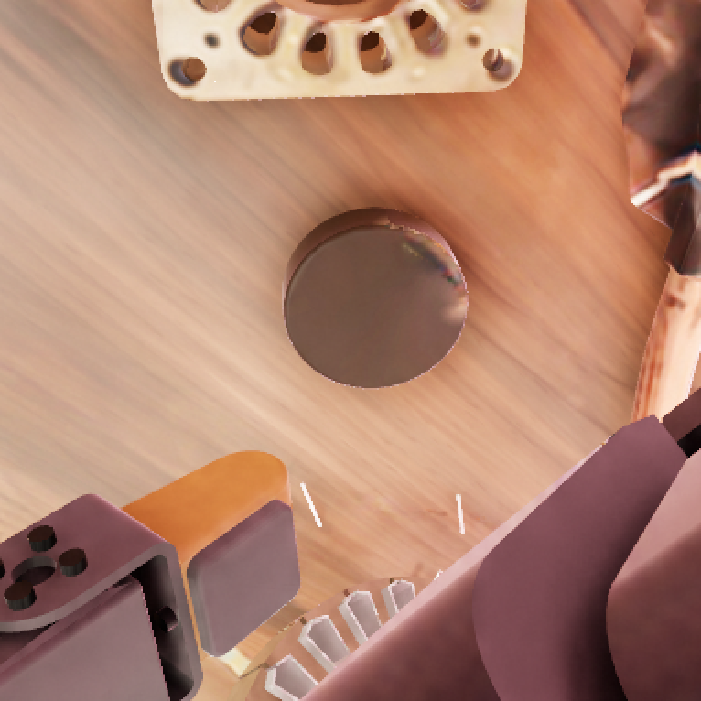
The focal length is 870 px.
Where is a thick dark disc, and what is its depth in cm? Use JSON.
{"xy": [363, 310], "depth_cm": 21.8}
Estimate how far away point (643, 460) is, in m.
0.060
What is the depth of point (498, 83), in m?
0.186
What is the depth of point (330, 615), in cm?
22.3
